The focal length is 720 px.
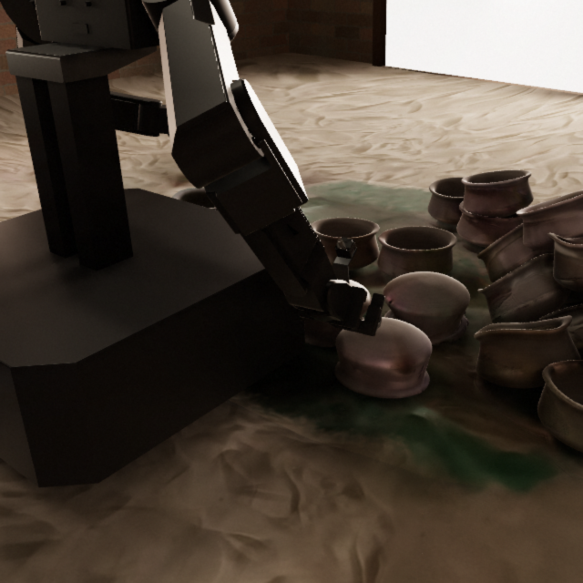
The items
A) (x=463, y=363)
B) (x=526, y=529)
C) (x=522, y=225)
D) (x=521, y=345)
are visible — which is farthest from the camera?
(x=522, y=225)

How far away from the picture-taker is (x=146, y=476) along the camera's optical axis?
1.157 metres

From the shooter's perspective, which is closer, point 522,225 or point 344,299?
point 344,299

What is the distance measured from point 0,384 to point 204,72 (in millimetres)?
528

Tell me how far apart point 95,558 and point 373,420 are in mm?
510

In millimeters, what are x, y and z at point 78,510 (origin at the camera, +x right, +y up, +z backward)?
(-322, -332, -1094)

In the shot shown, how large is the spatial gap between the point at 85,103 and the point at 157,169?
62.97 inches

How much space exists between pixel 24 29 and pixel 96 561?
966 millimetres

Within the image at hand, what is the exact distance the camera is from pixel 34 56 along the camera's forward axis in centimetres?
113.2

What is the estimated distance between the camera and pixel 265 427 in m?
1.259

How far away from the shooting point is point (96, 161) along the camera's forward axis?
1.193 meters

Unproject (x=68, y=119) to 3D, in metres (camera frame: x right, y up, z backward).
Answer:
(-0.352, 0.271, -1.141)

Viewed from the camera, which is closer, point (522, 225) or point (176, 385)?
point (176, 385)

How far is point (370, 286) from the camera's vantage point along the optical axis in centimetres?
176.1

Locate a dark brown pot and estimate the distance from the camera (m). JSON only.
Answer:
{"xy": [500, 364], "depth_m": 1.281}

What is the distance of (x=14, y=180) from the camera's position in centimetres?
265.8

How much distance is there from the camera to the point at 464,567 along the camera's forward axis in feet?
3.225

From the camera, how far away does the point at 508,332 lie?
126.5cm
